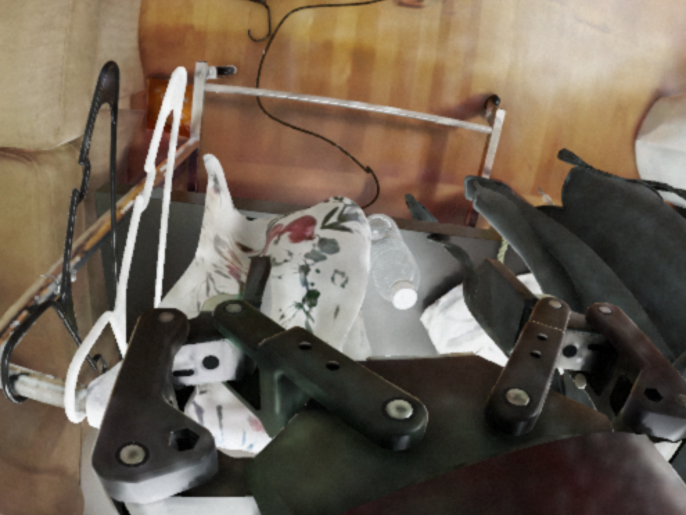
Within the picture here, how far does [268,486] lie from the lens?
6.5cm

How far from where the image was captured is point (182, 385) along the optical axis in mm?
109

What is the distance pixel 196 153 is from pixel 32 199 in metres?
0.401

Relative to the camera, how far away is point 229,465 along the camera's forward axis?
0.242 feet

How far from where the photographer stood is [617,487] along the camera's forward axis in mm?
36

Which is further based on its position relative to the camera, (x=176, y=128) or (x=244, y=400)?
(x=176, y=128)

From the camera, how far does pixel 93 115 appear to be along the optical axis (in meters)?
0.298

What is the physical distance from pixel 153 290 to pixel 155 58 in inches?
23.75

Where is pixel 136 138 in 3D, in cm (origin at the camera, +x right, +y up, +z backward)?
(-53.9, 30.6, -95.8)

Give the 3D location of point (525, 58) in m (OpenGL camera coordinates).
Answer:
(0.507, 0.519, -0.959)

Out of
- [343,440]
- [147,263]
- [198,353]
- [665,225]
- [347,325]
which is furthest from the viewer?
[147,263]

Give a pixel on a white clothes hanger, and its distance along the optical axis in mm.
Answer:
(172, 90), 315 mm

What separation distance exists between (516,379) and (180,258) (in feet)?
2.067

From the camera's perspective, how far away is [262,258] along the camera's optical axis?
0.494 feet

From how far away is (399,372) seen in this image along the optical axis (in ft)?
0.321

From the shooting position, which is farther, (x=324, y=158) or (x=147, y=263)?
(x=324, y=158)

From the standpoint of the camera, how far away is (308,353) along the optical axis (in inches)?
3.57

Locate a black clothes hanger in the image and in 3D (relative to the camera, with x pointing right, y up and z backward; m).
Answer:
[108, 86], at (-0.217, 0.156, -0.319)

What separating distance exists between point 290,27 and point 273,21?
0.140 feet
